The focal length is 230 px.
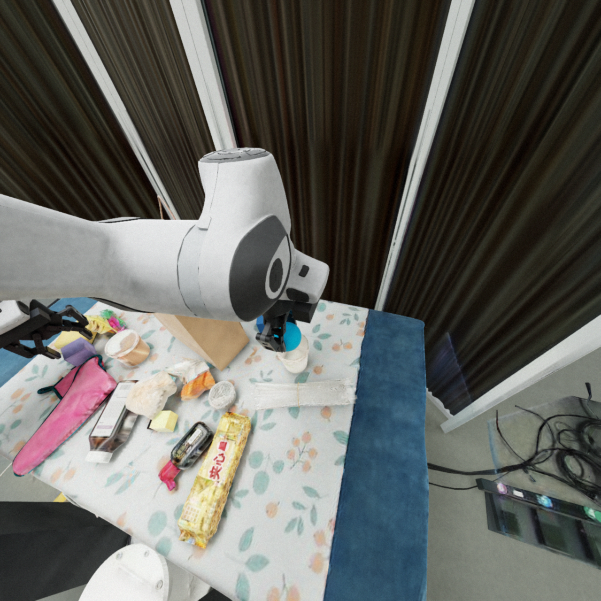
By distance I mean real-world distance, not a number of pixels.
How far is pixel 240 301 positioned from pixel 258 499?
1.361ft

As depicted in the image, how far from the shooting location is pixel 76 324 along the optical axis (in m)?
0.59

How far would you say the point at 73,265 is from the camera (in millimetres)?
167

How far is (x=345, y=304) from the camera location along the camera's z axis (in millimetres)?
683

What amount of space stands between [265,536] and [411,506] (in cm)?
24.5

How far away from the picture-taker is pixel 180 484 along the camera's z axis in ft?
1.43

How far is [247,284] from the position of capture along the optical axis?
0.619 ft

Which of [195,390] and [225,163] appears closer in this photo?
[225,163]

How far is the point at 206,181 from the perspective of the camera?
21.1cm

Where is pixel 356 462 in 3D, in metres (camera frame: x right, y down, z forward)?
(0.104, 0.302, 0.435)

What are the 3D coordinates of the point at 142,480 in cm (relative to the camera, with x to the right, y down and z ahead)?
(-30.2, 34.4, 44.7)

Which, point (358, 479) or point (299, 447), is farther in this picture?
point (299, 447)

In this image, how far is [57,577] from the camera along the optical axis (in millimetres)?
606

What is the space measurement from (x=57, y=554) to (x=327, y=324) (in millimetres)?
903

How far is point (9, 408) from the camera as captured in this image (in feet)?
1.86

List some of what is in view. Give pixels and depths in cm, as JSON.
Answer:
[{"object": "purple block", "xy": [76, 355], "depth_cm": 60.2}, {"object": "gold snack package", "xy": [212, 473], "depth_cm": 40.9}, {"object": "dark brown bottle", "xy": [116, 429], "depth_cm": 47.2}]

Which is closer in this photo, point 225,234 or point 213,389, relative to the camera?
point 225,234

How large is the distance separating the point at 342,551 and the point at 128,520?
1.213 feet
